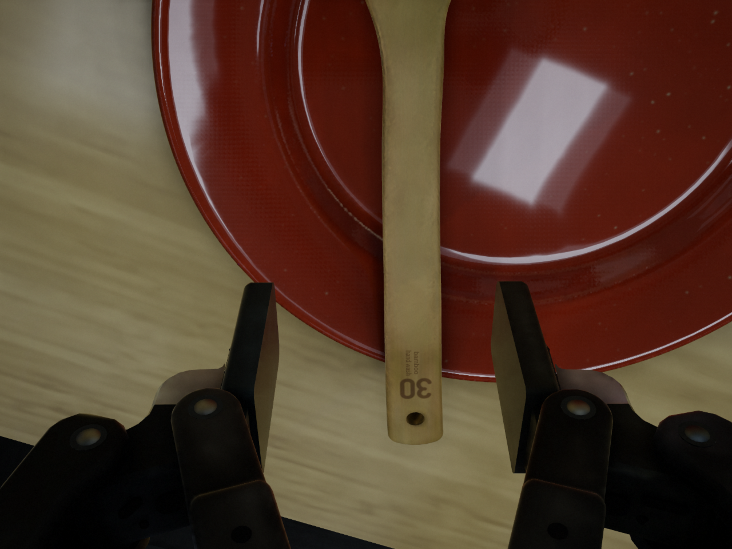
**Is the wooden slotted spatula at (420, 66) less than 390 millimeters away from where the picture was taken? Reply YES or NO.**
YES.

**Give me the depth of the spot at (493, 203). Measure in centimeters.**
I'd estimate 30.3 centimeters.

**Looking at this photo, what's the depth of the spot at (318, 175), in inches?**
11.6 inches, roughly.

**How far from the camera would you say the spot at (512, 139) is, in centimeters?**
Roughly 28.8 centimeters.

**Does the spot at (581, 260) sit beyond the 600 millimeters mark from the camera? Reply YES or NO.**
NO.

